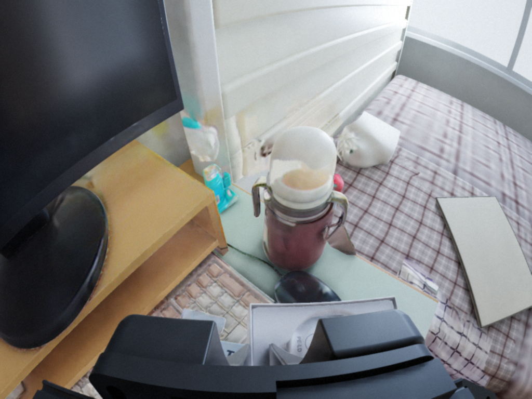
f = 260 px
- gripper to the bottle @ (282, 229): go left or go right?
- In the photo, the bottle @ (282, 229) is found to the right of the gripper.
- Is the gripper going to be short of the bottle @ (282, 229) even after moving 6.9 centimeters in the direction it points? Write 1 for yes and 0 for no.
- 1
